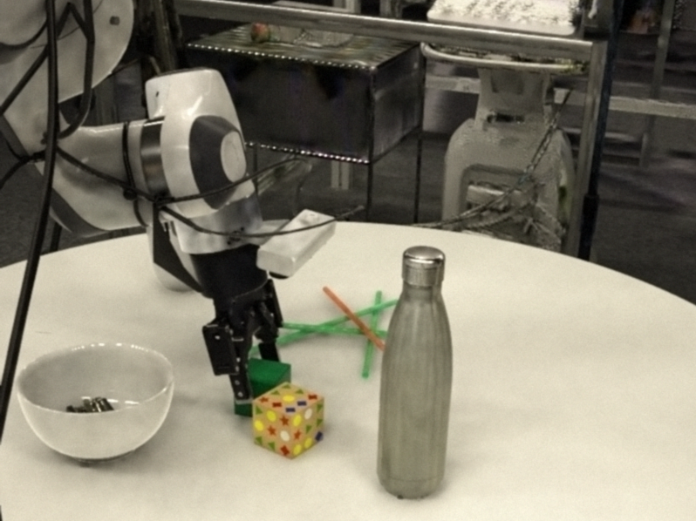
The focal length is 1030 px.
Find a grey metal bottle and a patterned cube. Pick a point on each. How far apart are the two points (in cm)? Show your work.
Grey metal bottle: pixel (405, 356), depth ≈ 95.0 cm
Patterned cube: pixel (283, 416), depth ≈ 105.7 cm
Difference across the image ≈ 14.3 cm
Depth difference = 105.7 - 95.0 = 10.7 cm
Straight-line distance = √(difference across the image² + depth difference²) = √(14.3² + 10.7²) = 17.9 cm
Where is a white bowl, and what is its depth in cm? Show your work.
Location: (100, 434)
Opposite edges: (20, 402), (170, 402)
Span in pixels = 170 - 20 = 150 px
Physical span ≈ 14.0 cm
Distance = focal length × physical span / span in pixels = 1030 × 14.0 / 150 = 96.1 cm
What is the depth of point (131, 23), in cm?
76.1
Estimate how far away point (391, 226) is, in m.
1.718
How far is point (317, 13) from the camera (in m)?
2.576
